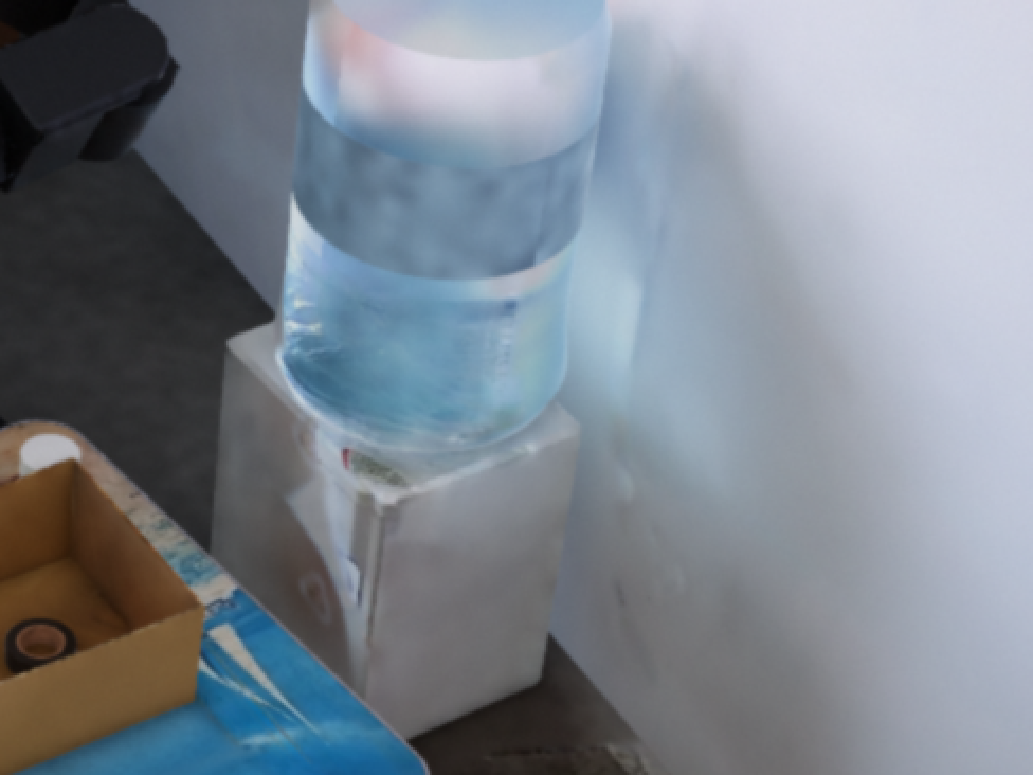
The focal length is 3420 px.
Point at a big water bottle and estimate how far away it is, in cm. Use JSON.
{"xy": [462, 206], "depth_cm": 302.7}
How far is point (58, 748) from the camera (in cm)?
273.3
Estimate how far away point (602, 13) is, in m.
3.016
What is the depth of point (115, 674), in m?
2.715
